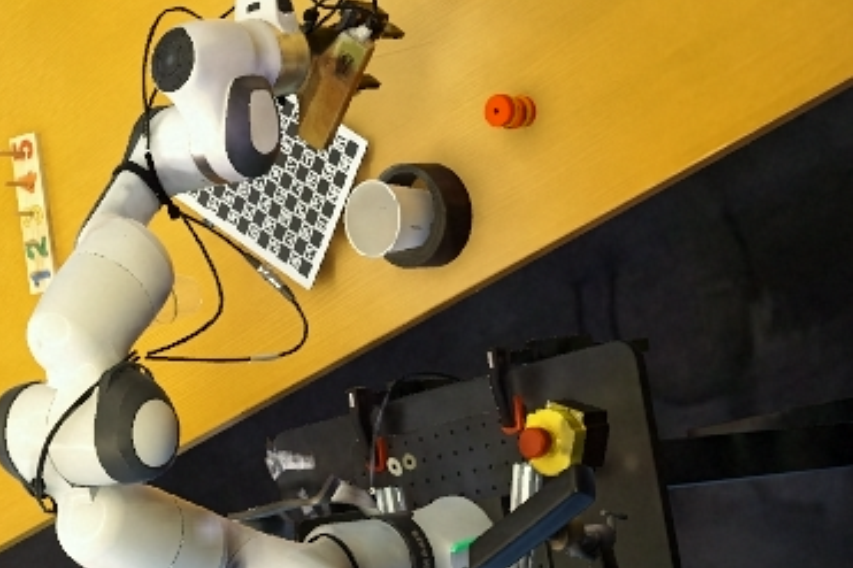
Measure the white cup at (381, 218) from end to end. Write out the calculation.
True size ≈ 10.3 cm
Edge pixels: (345, 218), (433, 218)
Size in pixels = 433 - 345 = 88 px
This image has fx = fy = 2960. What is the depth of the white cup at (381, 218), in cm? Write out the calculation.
Distance from the camera = focal length × true size / size in pixels = 2960 × 10.3 / 88 = 346.5 cm
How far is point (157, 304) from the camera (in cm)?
307.7
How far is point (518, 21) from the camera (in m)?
3.377
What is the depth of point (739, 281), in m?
4.382
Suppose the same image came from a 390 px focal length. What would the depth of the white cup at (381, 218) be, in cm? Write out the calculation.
Distance from the camera = focal length × true size / size in pixels = 390 × 10.3 / 88 = 45.6 cm
